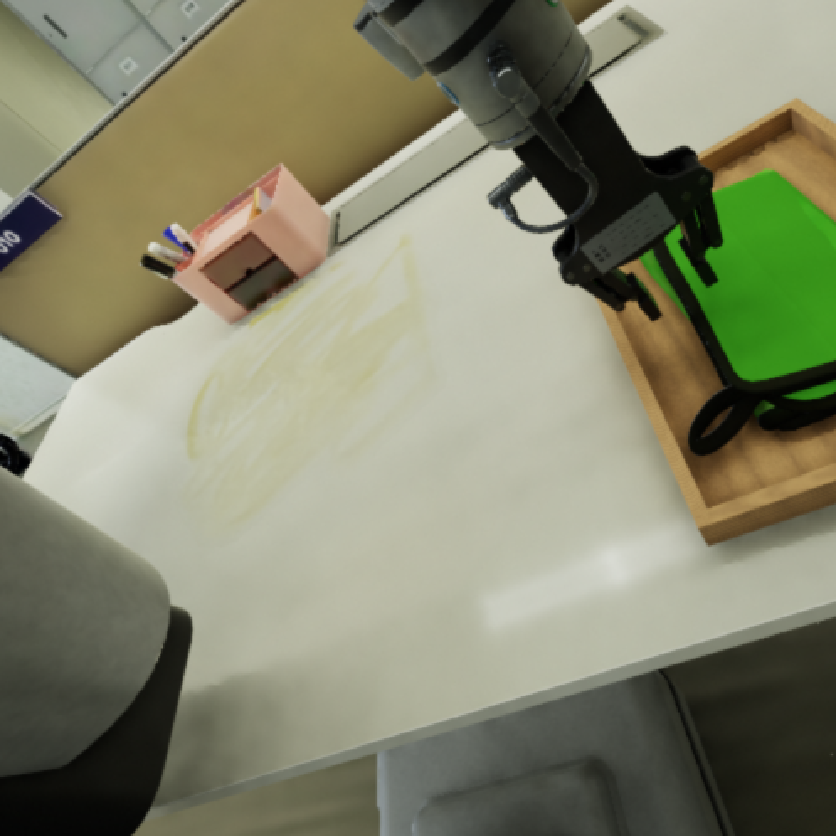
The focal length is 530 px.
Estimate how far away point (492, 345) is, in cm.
46.2
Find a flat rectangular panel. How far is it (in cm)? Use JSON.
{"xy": [337, 248], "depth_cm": 75.0}
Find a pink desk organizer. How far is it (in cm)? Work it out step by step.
Position in the image: (249, 268)
Edge pixels: (193, 296), (316, 202)
Span in pixels = sqrt((316 - 193)^2 + (296 - 202)^2) = 155 px
Actual span: about 22.4 cm
Distance = focal length * actual span / span in pixels = 530 * 22.4 / 155 = 76.6 cm
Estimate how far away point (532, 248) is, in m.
0.510
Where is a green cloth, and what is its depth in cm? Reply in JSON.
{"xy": [828, 354], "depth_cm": 27.8}
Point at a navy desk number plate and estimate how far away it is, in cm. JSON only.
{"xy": [41, 212], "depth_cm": 84.4}
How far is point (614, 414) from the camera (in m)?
0.356
